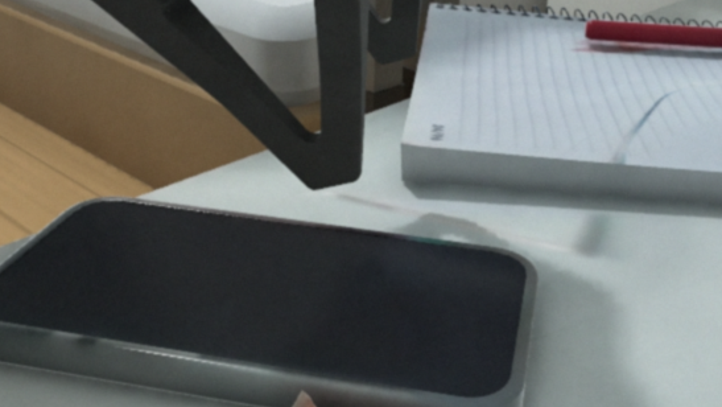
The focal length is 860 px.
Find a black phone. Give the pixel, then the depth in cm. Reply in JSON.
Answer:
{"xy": [215, 278], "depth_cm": 24.9}

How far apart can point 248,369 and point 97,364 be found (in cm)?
4.0

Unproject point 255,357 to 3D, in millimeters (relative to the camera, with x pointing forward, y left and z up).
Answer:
(216, 26, -38)

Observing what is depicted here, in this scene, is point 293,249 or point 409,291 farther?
point 293,249

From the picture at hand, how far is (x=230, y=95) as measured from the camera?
0.703ft

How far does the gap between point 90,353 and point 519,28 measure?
32.0 centimetres

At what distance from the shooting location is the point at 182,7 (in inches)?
8.15

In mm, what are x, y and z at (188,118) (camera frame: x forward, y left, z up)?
(1842, 362, 179)

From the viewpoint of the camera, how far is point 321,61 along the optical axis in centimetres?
20.4

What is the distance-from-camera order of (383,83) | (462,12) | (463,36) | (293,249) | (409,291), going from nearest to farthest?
(409,291)
(293,249)
(463,36)
(462,12)
(383,83)

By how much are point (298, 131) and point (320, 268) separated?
0.05m

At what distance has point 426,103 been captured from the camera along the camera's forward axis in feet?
1.20

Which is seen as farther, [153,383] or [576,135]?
[576,135]

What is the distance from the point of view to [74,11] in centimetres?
205.2

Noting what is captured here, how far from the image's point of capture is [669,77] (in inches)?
16.17

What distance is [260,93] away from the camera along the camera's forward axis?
215 mm

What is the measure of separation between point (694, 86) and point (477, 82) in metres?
0.10

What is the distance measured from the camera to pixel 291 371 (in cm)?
21.1

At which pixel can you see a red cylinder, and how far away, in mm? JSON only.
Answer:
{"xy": [694, 38], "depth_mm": 438}
